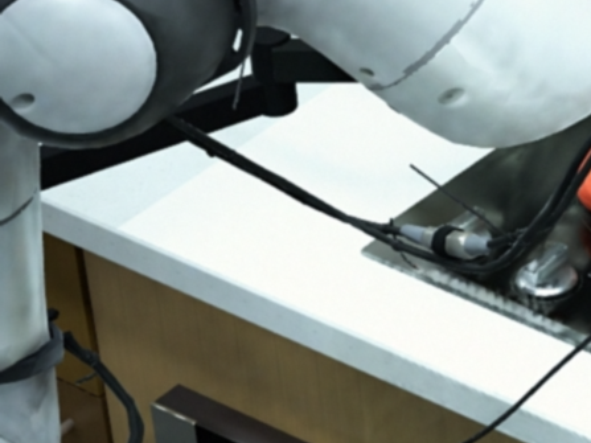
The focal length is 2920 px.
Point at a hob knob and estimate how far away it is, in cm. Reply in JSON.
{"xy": [551, 277], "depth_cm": 198.6}
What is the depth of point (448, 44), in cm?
122.2
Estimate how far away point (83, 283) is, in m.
2.18
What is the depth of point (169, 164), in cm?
214.9
